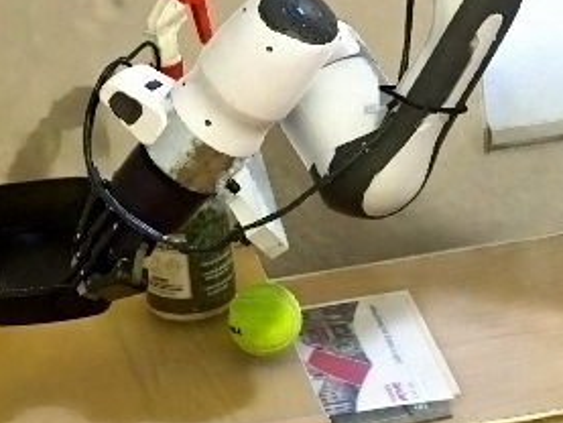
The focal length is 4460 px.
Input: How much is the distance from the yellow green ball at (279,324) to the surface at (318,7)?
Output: It comes to 46 centimeters.
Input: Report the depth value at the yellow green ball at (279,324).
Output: The yellow green ball at (279,324) sits about 402 centimeters away.
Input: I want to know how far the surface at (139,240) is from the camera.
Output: The camera is 372 centimeters from the surface at (139,240).
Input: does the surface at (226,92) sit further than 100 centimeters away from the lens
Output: yep
